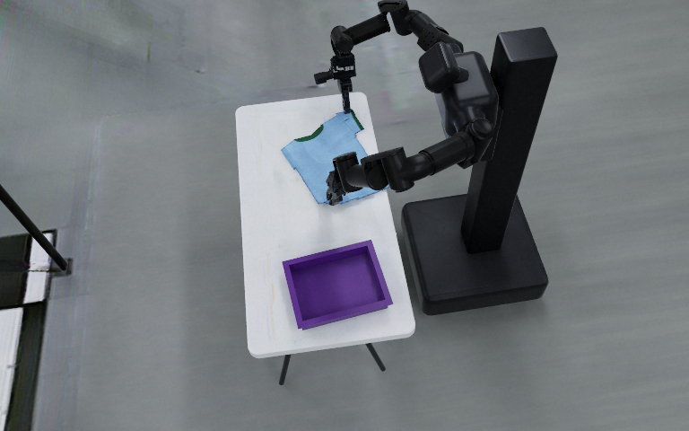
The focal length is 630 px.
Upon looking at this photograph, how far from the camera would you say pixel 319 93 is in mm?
3931

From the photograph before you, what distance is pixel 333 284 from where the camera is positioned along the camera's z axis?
91.45 inches

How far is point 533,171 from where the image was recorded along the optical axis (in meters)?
3.529

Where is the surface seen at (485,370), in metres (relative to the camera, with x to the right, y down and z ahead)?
(0.653, 0.716, 2.897)

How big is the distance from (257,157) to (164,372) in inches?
44.22

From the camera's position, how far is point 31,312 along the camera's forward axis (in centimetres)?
314.6

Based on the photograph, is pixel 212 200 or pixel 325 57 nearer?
pixel 212 200

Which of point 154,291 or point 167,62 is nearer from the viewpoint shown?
point 154,291

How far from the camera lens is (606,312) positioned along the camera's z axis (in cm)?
303.5

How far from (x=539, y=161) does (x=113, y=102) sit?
2627 millimetres

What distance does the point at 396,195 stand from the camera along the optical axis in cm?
347.2

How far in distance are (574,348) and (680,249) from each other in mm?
836

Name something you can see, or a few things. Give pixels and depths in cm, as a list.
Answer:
- tub (323, 288): 231.4 cm

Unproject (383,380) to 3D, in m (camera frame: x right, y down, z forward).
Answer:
(0.180, 0.759, 2.888)

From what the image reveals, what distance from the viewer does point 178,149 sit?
3.715 m

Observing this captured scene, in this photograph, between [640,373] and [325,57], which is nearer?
[640,373]

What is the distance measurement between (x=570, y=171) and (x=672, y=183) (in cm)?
54.7

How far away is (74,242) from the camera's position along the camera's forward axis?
3.371 m
